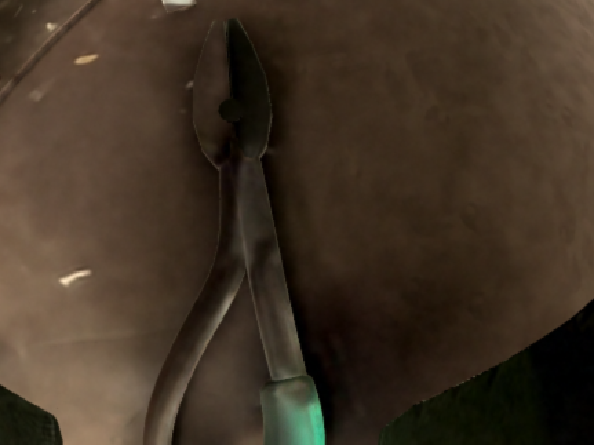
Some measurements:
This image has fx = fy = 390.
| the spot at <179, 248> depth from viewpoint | 11.7 cm |
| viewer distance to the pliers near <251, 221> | 11.0 cm |
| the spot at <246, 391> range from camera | 11.2 cm |
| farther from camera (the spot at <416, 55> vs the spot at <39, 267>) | the spot at <416, 55> |
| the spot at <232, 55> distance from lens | 11.9 cm |
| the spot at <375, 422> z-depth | 11.4 cm |
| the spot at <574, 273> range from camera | 13.0 cm |
